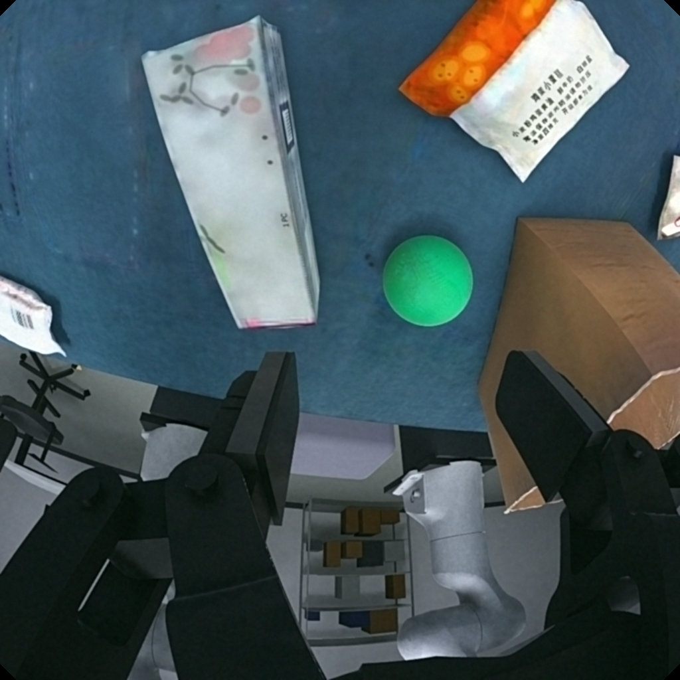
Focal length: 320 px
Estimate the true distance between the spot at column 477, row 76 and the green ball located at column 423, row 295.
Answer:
The distance is about 134 mm.
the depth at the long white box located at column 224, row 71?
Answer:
105 mm from the camera.
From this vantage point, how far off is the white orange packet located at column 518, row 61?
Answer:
Maybe 107 mm.
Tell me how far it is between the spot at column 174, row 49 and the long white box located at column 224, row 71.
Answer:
About 29 mm.
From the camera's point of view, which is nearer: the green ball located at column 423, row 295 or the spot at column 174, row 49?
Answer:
Looks like the spot at column 174, row 49.
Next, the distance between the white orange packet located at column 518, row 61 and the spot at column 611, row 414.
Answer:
It's about 189 mm.
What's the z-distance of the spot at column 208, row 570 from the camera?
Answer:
The depth is 28 mm.
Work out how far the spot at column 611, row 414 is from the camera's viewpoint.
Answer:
The spot at column 611, row 414 sits about 118 mm away.
